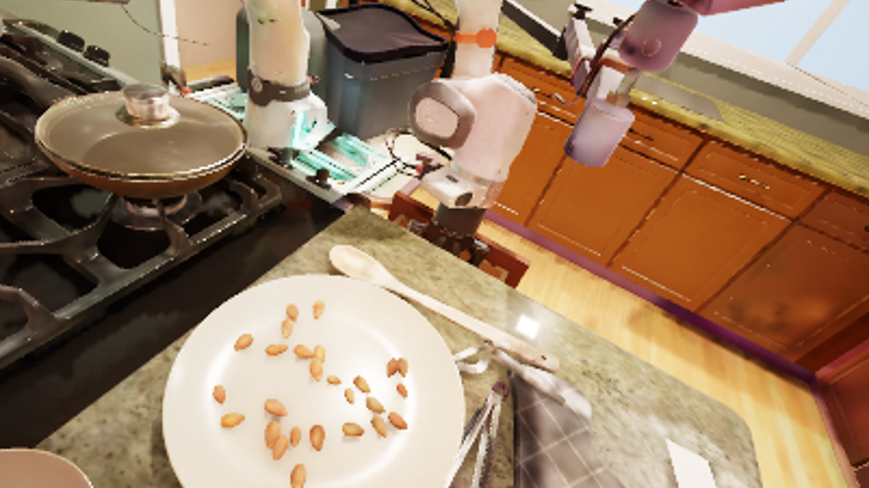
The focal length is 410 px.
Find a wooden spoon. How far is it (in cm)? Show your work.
Location: (358, 270)
Endpoints: (329, 251), (558, 366)
Size in pixels = √((558 − 329)² + (366 − 251)²) = 256 px
Actual size ≈ 30.1 cm
Distance from the camera = focal length × actual size ÷ size in pixels = 410 × 30.1 ÷ 256 = 48.2 cm
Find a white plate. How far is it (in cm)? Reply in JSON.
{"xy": [241, 484], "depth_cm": 30.1}
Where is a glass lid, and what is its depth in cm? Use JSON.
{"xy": [193, 131], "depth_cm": 45.0}
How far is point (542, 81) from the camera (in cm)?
184.6
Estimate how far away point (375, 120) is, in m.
1.066
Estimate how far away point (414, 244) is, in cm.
58.4
